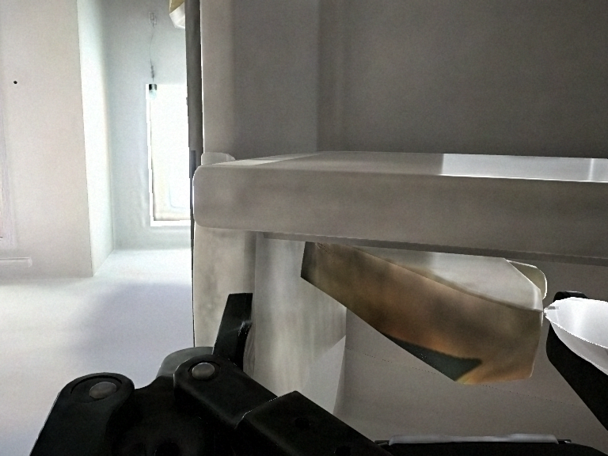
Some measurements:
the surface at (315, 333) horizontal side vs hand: left
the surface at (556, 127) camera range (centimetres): 25
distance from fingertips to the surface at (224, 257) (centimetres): 6
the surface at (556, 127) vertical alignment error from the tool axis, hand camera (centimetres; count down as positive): -4
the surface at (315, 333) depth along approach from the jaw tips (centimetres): 8
